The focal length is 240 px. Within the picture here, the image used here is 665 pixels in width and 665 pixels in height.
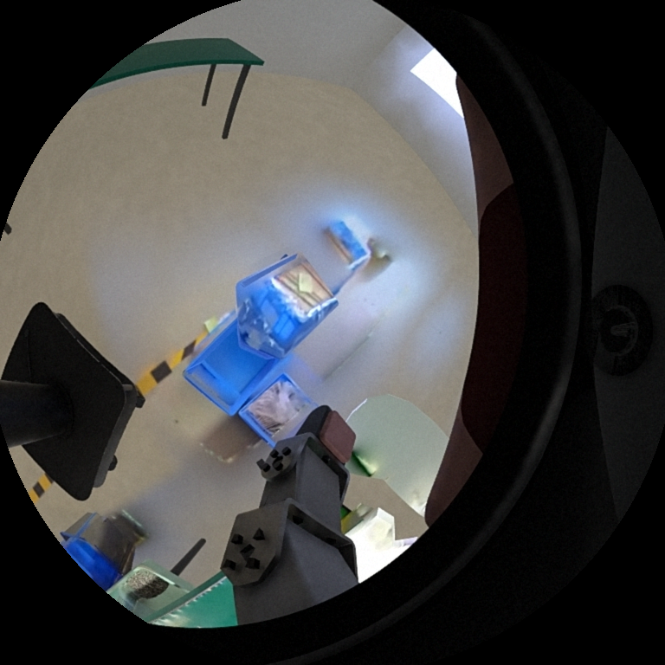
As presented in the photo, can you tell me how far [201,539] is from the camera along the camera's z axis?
745 mm

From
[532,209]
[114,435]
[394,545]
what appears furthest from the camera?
[114,435]

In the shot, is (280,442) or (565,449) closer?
(565,449)

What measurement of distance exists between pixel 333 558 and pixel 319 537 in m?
0.01

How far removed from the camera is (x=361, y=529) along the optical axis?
441 mm

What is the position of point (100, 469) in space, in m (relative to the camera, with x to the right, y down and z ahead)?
(-0.901, 0.534, 0.490)

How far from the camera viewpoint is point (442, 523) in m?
0.01

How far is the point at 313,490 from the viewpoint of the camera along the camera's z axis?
0.08 meters

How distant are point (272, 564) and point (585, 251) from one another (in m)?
0.13

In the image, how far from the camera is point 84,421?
1.408 ft

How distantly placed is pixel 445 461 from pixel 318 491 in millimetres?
83

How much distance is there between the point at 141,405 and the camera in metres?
0.77

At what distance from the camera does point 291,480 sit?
76 mm

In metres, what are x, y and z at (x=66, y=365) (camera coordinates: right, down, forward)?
(-0.898, 0.112, 0.427)

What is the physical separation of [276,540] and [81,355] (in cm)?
92.6

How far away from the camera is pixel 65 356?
43.0 cm

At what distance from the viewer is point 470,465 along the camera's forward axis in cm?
1.3

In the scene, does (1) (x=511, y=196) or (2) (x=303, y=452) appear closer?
(1) (x=511, y=196)

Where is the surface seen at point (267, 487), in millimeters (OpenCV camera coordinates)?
(-27, 63, 80)

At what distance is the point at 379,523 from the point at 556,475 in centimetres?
65.7

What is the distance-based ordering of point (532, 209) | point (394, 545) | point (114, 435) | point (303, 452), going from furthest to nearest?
point (114, 435)
point (394, 545)
point (303, 452)
point (532, 209)

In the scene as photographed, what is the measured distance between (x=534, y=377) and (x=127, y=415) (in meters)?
1.04

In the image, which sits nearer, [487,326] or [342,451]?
[487,326]
